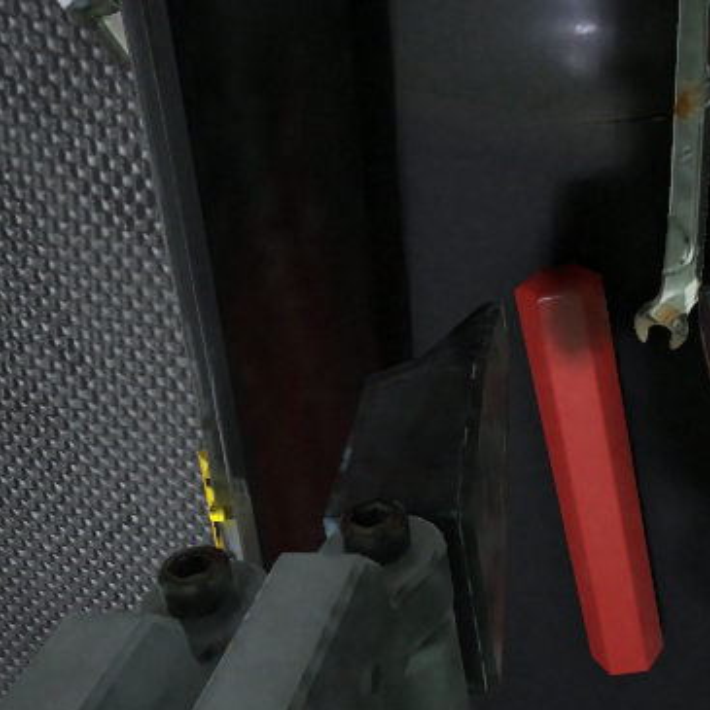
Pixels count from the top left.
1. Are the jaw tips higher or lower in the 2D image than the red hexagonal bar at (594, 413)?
higher
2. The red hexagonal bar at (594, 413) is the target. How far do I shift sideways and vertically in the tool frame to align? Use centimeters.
right 0.9 centimeters, down 8.9 centimeters
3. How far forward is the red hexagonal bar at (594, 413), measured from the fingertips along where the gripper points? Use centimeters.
13.0 centimeters
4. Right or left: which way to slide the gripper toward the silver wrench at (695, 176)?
right
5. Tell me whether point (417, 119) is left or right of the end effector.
left
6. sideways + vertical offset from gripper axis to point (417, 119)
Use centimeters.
left 4.1 centimeters, down 1.0 centimeters
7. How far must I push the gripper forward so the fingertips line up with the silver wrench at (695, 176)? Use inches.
5.8 inches
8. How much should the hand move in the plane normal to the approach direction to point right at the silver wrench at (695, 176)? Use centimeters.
right 3.5 centimeters, down 2.4 centimeters
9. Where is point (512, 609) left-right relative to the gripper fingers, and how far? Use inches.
left 0.6 inches
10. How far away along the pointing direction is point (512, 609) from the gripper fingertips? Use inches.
6.0 inches
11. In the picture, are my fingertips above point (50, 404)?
yes
